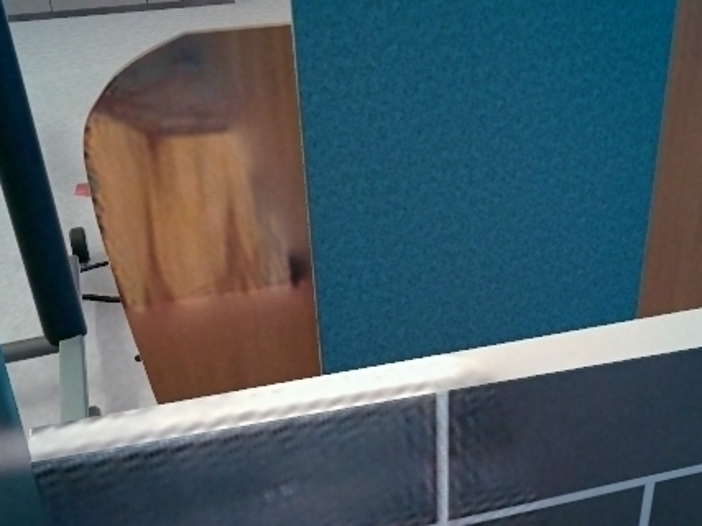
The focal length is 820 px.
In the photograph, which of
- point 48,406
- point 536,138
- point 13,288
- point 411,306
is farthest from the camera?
point 13,288

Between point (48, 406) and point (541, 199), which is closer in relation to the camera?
point (541, 199)

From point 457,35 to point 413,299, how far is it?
29.2cm

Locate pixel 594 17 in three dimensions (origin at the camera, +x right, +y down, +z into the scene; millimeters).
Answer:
(242, -245, 813)

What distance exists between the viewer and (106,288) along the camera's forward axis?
156.4 cm

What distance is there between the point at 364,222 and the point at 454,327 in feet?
0.591

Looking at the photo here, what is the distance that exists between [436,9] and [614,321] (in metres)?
0.450

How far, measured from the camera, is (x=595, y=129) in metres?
0.870

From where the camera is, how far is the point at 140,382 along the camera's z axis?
1.290 m

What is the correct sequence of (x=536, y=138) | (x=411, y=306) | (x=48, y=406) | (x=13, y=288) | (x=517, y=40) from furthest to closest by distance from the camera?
(x=13, y=288)
(x=48, y=406)
(x=411, y=306)
(x=536, y=138)
(x=517, y=40)

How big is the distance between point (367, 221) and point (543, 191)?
19.8 cm

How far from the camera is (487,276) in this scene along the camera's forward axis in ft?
3.036

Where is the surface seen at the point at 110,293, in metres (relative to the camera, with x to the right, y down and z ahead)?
(-0.446, 0.057, 1.546)

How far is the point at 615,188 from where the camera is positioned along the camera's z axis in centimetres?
90.9

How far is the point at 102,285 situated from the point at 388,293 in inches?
33.20

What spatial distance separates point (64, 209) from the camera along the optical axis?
75.08 inches

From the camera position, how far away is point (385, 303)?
0.911 metres

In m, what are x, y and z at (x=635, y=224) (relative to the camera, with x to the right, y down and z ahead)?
(0.327, -0.044, 0.937)

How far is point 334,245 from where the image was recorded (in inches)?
34.06

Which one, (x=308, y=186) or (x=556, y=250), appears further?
(x=556, y=250)

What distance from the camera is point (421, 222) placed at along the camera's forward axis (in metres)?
0.875

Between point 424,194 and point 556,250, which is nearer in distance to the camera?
point 424,194

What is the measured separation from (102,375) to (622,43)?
915 millimetres
